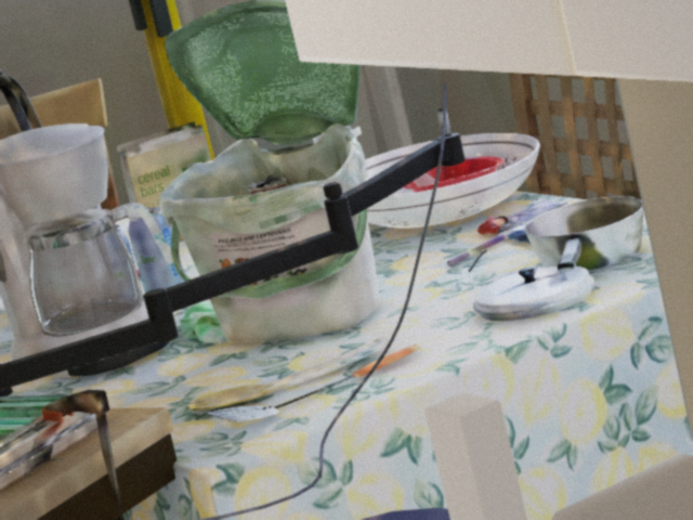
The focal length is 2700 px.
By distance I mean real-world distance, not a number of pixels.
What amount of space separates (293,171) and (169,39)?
0.247 m

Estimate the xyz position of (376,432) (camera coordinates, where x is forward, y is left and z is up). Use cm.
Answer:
(323.6, -3.6, -20.7)

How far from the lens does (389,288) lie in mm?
3723

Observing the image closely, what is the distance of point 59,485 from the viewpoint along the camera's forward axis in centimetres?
303.2

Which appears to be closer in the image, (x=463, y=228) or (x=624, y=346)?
(x=624, y=346)

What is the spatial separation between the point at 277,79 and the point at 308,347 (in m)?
0.388

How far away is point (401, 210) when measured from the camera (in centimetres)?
393.4

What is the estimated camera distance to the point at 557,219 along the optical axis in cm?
369.0

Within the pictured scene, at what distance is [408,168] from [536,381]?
44.8 cm

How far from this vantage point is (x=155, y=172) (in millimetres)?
4257

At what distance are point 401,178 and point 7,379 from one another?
0.504m

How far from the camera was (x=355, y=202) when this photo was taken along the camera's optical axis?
9.665 feet

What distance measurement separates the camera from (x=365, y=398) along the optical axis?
3.270 meters

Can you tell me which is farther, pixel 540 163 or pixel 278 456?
pixel 540 163

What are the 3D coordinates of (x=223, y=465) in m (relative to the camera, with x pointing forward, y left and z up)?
(3.150, 0.143, -0.240)

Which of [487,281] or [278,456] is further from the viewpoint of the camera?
[487,281]

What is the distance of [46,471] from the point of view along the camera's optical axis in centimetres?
305.9
